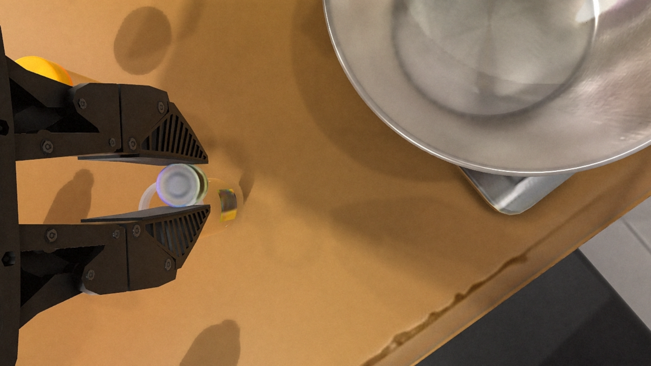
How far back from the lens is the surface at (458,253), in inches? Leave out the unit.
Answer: 10.2
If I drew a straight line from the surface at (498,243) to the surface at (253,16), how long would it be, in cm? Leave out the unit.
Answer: 24.0
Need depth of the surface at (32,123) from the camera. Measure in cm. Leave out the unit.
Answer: 10.1
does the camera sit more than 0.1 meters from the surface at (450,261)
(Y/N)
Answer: Y
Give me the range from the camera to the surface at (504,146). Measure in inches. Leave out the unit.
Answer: 7.9
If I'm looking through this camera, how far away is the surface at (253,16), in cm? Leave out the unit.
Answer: 28.1
